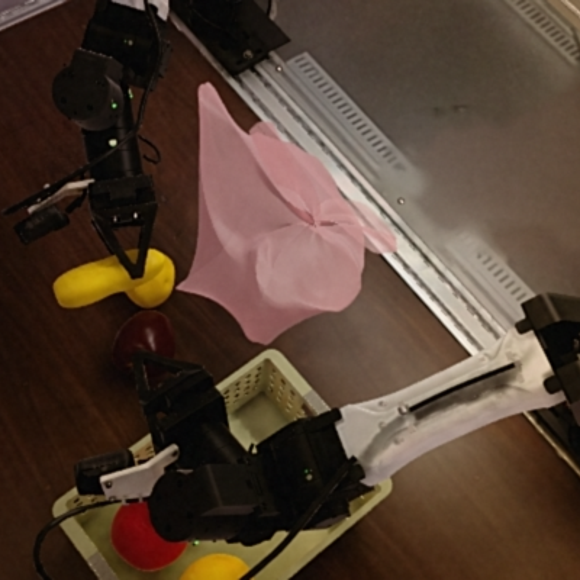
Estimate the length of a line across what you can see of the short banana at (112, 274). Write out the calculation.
True size ≈ 11.7 cm
Edge pixels: (55, 295), (163, 257)
Apparent size = √((163 − 55)² + (295 − 257)²) = 114 px
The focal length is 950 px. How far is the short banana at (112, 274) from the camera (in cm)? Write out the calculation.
Distance = focal length × true size / apparent size = 950 × 11.7 / 114 = 97.5 cm
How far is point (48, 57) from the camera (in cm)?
134.5
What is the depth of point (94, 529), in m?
1.043
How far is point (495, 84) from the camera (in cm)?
141.4
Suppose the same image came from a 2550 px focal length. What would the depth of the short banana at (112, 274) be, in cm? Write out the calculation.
Distance = focal length × true size / apparent size = 2550 × 11.7 / 114 = 261.7 cm
